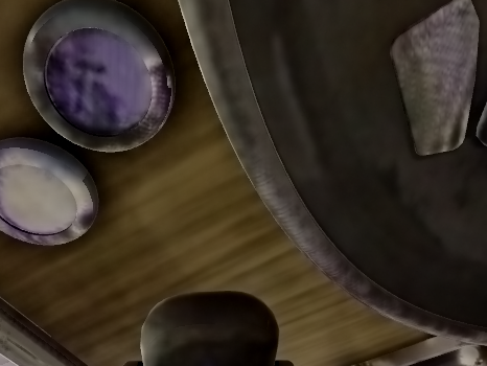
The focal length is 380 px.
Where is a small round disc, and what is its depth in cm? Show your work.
Location: (119, 64)
Opposite edges: (49, 124), (150, 23)
Span in the image = sqrt((150 - 49)^2 + (124 - 23)^2) = 143 px
Actual span ≈ 3.7 cm
Distance from the camera = focal length * actual span / span in the image = 380 * 3.7 / 143 = 9.8 cm
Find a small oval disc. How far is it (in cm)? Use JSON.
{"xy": [58, 207], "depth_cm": 11.5}
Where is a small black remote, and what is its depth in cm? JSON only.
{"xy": [183, 349], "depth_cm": 8.9}
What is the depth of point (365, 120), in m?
0.09
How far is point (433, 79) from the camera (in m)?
0.09
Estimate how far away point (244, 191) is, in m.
0.13
